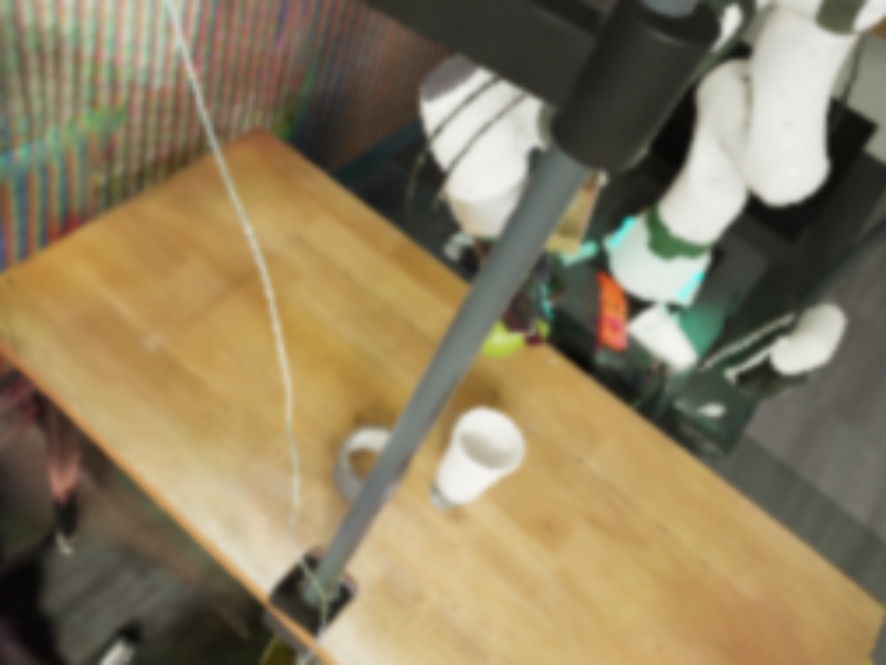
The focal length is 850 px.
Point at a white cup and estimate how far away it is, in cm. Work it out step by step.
Position in the image: (478, 442)
Endpoints: (439, 489), (509, 420)
Span in pixels = sqrt((509 - 439)^2 + (489 - 420)^2) = 98 px
Actual span ≈ 13.0 cm
Distance from the camera = focal length * actual span / span in pixels = 850 * 13.0 / 98 = 112.8 cm
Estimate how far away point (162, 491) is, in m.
1.04
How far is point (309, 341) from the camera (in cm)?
122.6
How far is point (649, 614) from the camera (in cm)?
109.4
